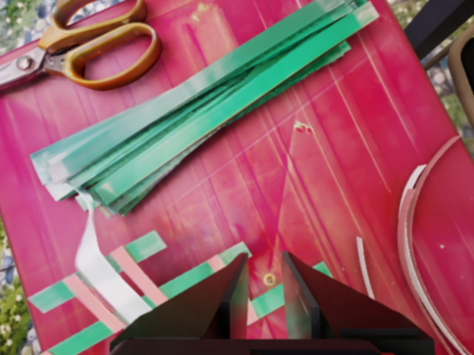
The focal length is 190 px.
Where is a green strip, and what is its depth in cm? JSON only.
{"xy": [300, 36], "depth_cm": 17.0}
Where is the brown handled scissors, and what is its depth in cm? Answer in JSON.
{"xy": [70, 4], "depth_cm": 18.9}
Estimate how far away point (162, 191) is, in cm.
18.3
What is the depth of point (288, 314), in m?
0.093
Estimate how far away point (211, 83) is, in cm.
17.1
